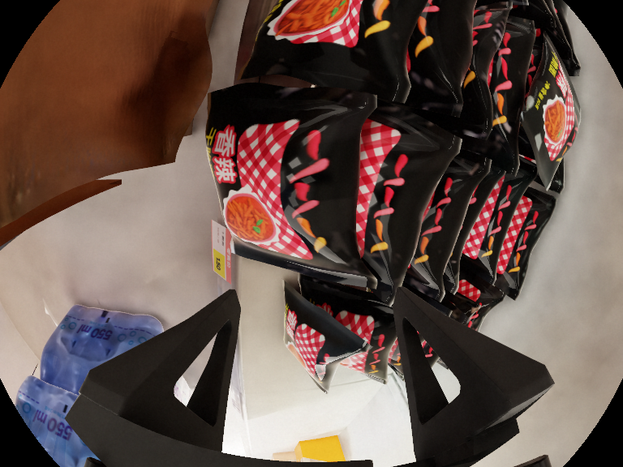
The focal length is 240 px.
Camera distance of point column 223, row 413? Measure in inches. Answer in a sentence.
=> Point column 223, row 413 lies at roughly 3.0 in from the camera.
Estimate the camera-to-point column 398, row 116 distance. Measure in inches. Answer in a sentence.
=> Point column 398, row 116 is at a depth of 5.9 in.
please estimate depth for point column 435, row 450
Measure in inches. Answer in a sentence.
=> Relative to the camera, point column 435, row 450 sits at a depth of 1.9 in.
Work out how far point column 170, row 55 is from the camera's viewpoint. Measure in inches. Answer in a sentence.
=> The distance from the camera to point column 170, row 55 is 2.7 in.
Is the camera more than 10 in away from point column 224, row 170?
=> No.
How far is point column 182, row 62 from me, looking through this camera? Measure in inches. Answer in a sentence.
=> In camera coordinates, point column 182, row 62 has a depth of 2.9 in.
